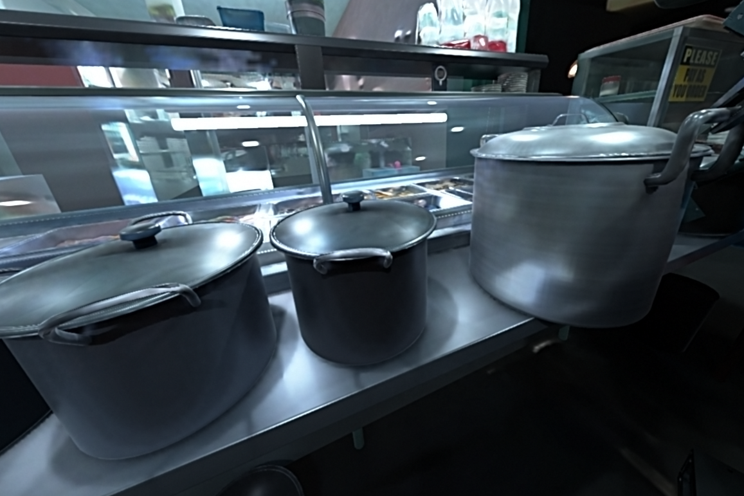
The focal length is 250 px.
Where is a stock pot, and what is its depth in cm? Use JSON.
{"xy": [181, 359], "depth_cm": 27.6}
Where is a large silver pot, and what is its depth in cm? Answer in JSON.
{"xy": [586, 244], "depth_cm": 38.5}
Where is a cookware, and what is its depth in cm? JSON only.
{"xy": [399, 231], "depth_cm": 35.5}
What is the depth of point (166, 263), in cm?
28.8
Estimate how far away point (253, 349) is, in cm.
35.5
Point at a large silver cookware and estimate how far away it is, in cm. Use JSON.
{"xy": [547, 139], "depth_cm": 40.8}
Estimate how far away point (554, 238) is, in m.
0.402
